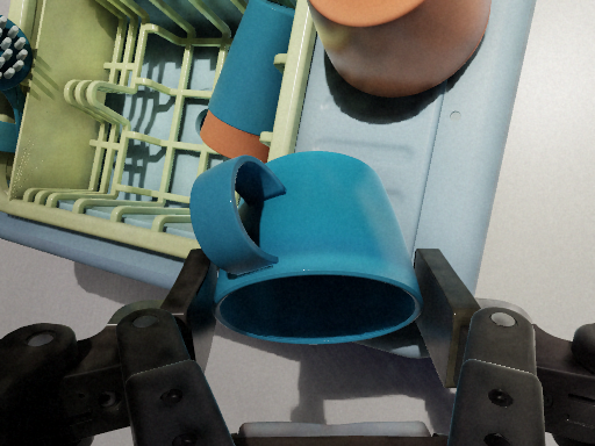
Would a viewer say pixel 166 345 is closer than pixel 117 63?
Yes

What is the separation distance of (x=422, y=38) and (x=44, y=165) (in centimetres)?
21.2

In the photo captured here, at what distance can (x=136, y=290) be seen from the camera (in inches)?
13.20

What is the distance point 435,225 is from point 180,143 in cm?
16.8

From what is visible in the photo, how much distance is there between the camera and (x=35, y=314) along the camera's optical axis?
37.5cm

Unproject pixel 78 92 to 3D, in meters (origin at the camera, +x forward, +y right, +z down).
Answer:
(0.242, -0.115, -0.069)

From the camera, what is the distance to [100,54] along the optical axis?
0.27 m

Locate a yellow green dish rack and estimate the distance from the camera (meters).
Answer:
(73, 79), 0.259 meters

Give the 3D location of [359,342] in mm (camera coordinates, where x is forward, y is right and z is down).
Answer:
(170, 23, 44)

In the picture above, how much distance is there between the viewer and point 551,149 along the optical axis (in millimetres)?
234

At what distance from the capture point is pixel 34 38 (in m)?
0.25

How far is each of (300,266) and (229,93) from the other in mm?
125

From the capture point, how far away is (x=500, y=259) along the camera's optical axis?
24.0 cm

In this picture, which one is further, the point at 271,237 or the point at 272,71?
the point at 272,71

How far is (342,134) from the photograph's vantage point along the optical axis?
0.566ft

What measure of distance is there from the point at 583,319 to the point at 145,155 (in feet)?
0.85

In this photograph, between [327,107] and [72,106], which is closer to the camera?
[327,107]

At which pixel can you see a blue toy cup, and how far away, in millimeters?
(337, 249), 109 millimeters

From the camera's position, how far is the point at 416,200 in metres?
0.16
